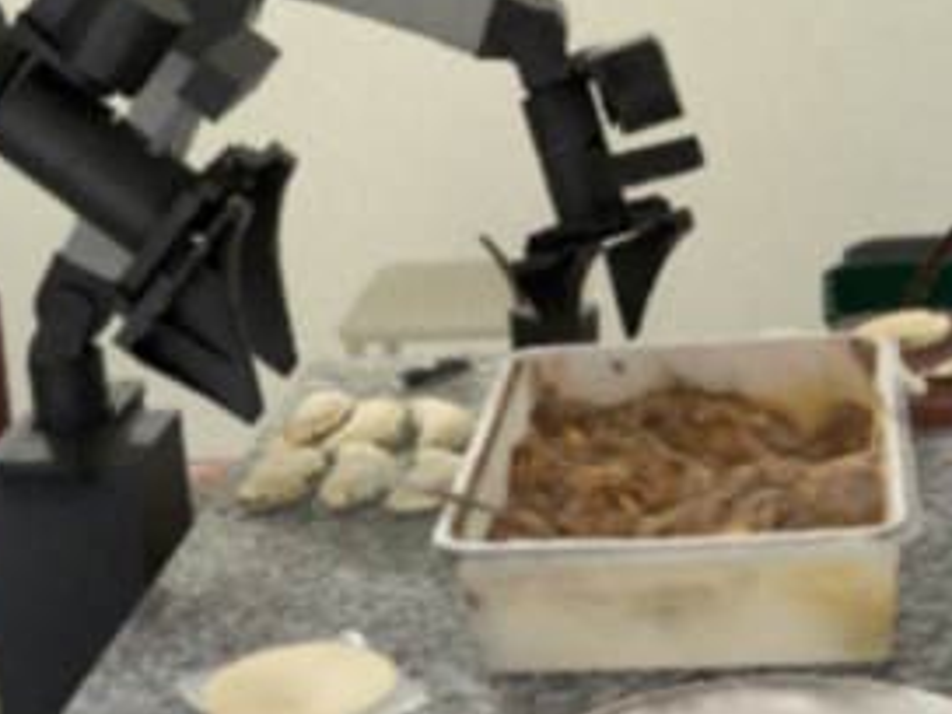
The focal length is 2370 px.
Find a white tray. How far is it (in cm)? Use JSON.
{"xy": [827, 607], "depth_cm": 139.9}
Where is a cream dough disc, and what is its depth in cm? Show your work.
Position in the image: (330, 670)
Opposite edges: (203, 687), (394, 687)
Size in pixels = 394 - 203 = 191 px
Real size ≈ 11.9 cm
Depth = focal length * real size / size in pixels = 2370 * 11.9 / 191 = 147.7 cm
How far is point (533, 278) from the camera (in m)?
1.856
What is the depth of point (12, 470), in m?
1.867
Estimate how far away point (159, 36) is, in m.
1.217
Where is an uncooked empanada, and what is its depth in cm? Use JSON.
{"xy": [260, 488], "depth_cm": 176.3}
